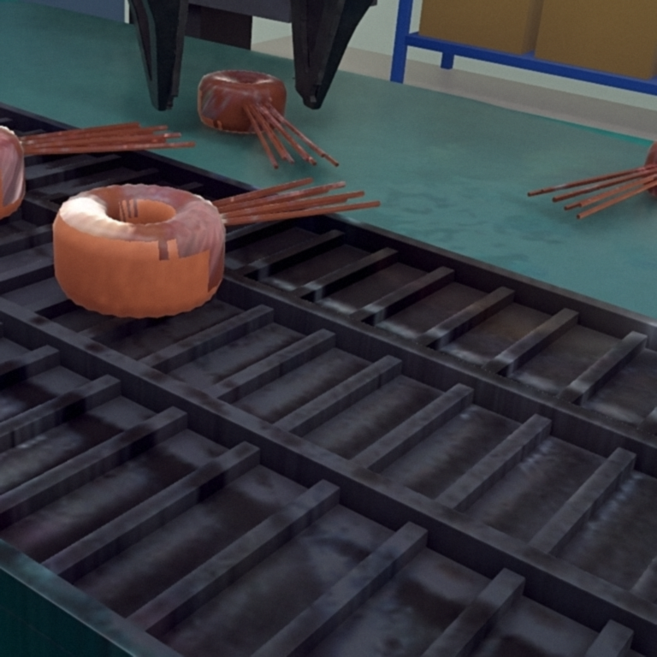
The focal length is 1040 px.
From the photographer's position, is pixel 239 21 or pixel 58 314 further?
pixel 239 21

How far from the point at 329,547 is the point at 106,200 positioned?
8.8 centimetres

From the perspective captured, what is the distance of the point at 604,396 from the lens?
0.648ft

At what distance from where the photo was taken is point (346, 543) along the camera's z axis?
15.1 centimetres

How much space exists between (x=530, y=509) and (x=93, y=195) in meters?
0.101

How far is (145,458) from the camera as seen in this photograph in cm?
16.6

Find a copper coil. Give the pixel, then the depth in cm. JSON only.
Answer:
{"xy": [223, 109], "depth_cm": 37.4}

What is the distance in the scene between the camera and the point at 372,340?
20.0cm

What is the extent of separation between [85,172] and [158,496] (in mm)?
153

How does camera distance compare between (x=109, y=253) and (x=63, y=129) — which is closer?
(x=109, y=253)

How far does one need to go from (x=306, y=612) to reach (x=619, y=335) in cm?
11.5

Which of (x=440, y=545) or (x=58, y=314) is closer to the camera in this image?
(x=440, y=545)

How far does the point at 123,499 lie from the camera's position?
155 mm

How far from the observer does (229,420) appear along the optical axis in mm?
168

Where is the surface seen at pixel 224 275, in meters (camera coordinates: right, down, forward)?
(-0.022, -0.011, 0.219)

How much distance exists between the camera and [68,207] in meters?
0.196

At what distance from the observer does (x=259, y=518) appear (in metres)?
0.154

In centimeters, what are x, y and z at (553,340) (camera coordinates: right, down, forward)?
(4.7, 0.3, 21.7)
